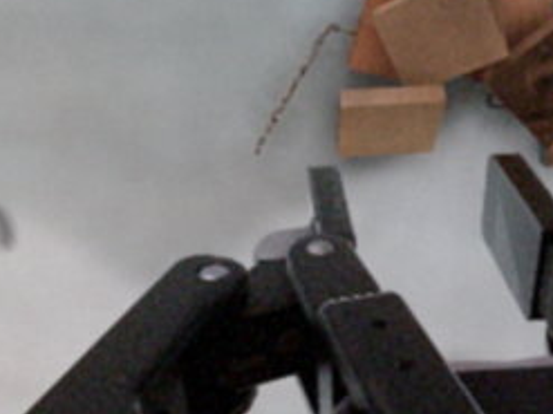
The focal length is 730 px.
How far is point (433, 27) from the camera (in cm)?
18.6
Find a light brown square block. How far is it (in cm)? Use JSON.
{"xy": [408, 128], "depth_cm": 20.3}
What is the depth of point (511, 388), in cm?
9.5
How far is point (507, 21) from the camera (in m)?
0.189
